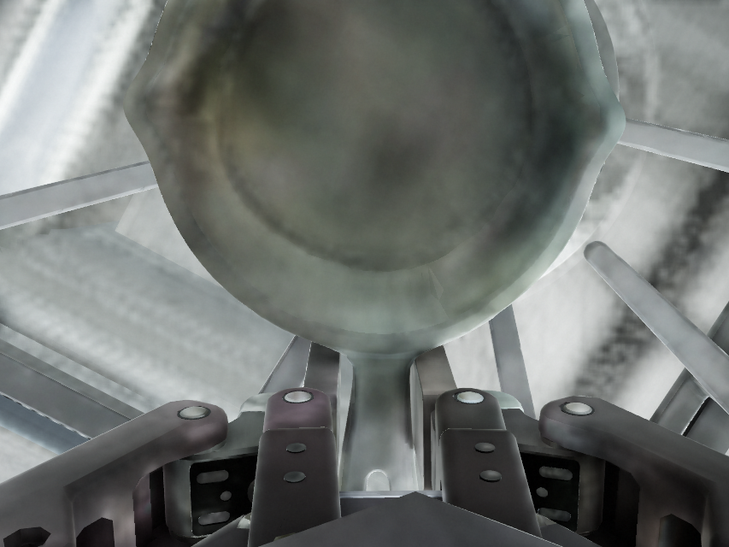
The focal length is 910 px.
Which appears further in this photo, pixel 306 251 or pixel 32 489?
pixel 306 251

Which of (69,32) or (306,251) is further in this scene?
(69,32)

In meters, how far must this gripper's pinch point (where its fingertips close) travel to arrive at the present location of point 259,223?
0.045

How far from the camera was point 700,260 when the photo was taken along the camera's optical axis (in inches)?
13.50

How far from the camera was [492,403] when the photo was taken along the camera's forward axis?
0.534ft

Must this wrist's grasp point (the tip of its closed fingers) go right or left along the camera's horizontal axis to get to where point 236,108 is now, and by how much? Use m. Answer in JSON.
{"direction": "left", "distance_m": 0.032}

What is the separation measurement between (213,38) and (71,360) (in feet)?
0.506

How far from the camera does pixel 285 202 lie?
0.677ft

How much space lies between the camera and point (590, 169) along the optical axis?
0.605 ft

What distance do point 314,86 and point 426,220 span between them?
0.128ft

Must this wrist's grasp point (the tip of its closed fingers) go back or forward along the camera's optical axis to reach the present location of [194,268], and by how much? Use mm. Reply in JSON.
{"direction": "forward", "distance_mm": 128}

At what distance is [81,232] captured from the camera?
13.20 inches

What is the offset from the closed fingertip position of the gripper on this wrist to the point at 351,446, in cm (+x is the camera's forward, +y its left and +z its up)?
(-1.5, 0.6, -1.3)

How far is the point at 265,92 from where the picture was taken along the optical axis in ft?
0.662

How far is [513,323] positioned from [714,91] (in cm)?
13.0

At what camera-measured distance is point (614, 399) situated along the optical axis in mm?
353

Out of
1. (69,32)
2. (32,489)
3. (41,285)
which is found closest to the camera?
(32,489)

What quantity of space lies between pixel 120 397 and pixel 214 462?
0.161 meters

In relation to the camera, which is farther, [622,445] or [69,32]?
[69,32]

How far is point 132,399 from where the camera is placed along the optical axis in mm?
307

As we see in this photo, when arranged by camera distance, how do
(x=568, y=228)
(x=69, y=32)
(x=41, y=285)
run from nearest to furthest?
(x=568, y=228) → (x=69, y=32) → (x=41, y=285)

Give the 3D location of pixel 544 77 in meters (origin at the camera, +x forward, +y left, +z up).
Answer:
(0.194, -0.039, 0.042)

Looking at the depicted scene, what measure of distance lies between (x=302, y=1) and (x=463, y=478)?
116 mm

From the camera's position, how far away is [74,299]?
325mm

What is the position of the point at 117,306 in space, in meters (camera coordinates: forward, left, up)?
(0.337, 0.092, -0.012)

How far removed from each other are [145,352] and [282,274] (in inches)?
5.26

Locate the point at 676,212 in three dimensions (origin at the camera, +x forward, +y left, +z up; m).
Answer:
(0.339, -0.117, 0.023)
